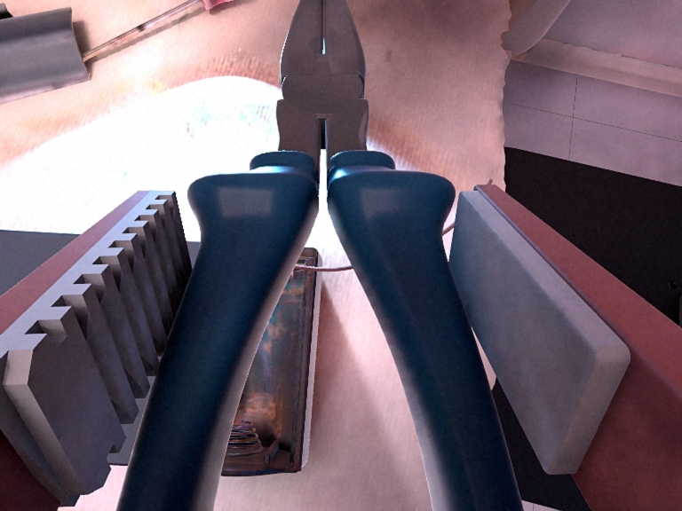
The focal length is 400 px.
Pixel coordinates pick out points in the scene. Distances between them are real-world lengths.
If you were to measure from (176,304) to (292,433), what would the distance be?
0.258 feet

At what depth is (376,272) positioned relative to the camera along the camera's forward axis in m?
0.07

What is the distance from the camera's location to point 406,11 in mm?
209

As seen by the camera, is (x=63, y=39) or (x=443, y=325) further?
(x=63, y=39)

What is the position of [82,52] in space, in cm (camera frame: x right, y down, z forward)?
(-12.8, -10.0, 19.7)

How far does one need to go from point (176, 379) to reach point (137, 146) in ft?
0.53

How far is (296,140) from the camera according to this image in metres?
0.09

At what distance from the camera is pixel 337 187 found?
0.07 meters

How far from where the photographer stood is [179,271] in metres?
0.07

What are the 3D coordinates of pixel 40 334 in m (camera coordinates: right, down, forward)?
(-0.027, 0.007, 0.035)

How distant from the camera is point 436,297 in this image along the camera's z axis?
0.06m

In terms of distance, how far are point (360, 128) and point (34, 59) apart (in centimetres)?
18.7

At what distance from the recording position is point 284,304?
0.16m

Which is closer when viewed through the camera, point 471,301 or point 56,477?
point 56,477

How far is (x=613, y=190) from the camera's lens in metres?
0.69

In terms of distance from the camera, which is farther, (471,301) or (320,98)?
(320,98)

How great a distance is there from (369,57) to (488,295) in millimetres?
178
